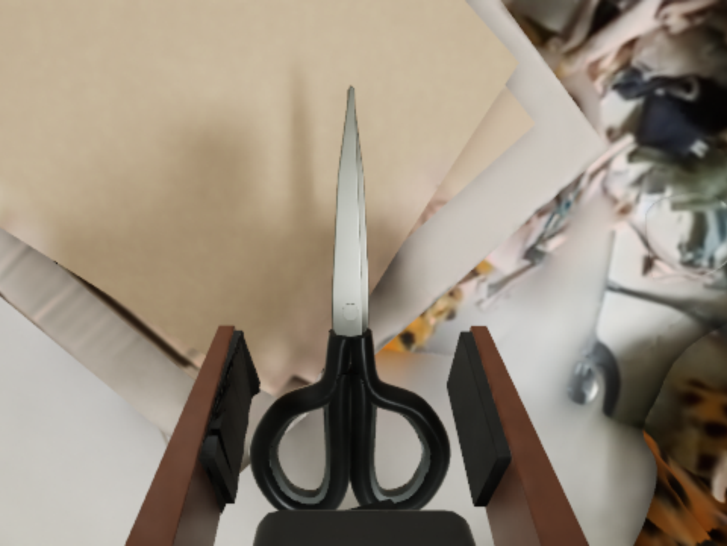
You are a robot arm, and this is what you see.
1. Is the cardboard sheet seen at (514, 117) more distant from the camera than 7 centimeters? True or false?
True.
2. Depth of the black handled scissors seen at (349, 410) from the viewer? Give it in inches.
5.0 inches.
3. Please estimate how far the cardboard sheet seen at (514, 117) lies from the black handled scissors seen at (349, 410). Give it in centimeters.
13.4 centimeters.
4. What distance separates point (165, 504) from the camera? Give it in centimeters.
7.5 centimeters.
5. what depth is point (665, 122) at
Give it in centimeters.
23.8 centimeters.
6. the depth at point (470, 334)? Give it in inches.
4.4 inches.
